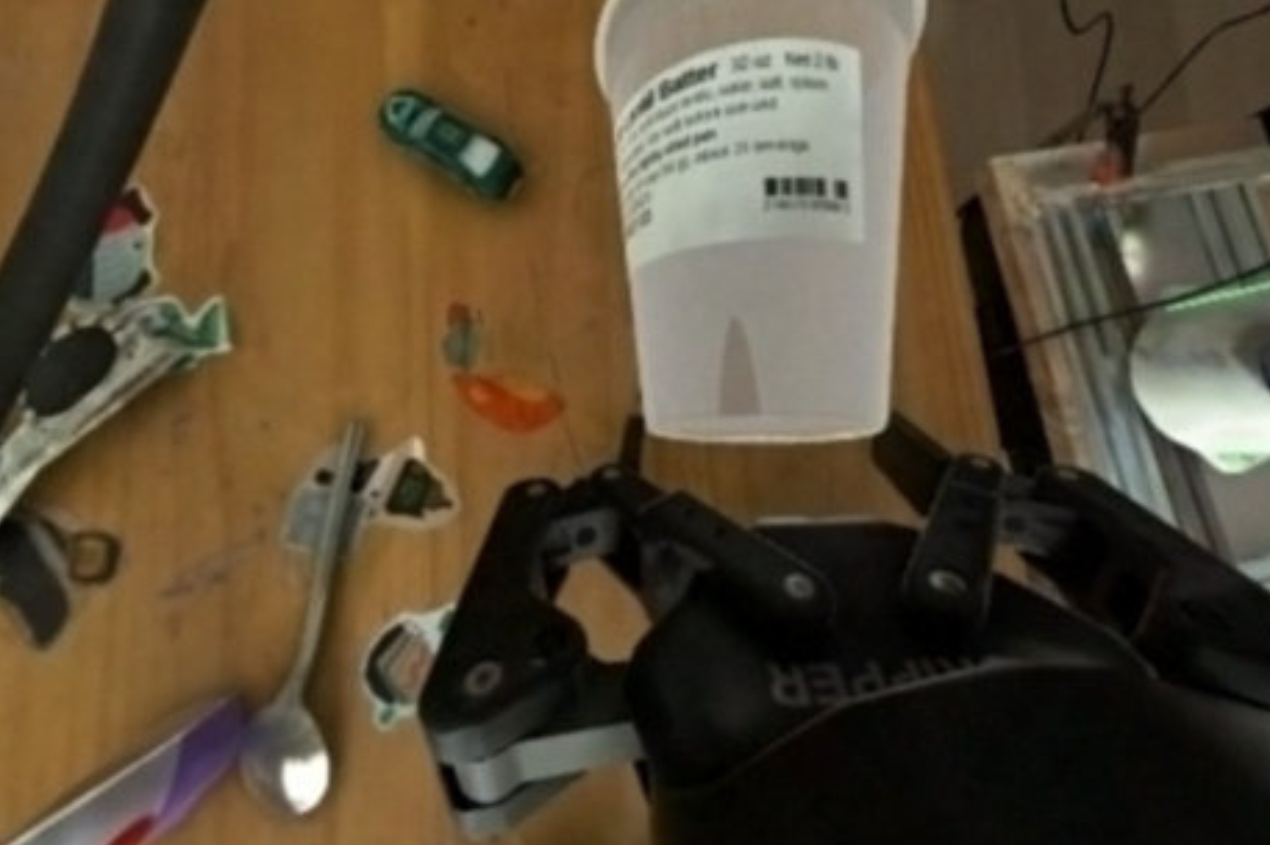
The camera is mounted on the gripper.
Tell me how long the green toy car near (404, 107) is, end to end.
I'd guess 7.2 centimeters.
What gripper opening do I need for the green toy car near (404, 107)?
That'd be about 2.6 centimeters.
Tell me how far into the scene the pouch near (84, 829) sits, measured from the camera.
12.6 centimeters or so.
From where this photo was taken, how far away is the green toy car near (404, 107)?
I'd say 19.8 centimeters.
